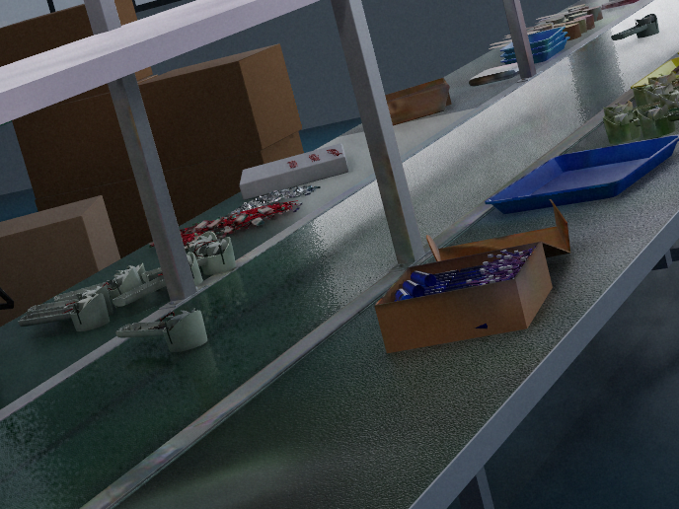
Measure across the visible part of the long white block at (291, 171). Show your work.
Physical size ≈ 24.7 cm
Opposite edges: (239, 186), (345, 157)
Apparent size = sqrt((345 - 239)^2 + (186 - 157)^2) = 110 px
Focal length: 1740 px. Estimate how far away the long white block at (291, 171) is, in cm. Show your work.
Depth = focal length * physical size / apparent size = 1740 * 24.7 / 110 = 390.7 cm
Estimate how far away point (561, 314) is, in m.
2.26
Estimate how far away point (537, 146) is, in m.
3.58
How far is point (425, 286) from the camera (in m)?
2.39
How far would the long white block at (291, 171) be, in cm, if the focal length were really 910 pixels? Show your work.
Depth = focal length * physical size / apparent size = 910 * 24.7 / 110 = 204.3 cm
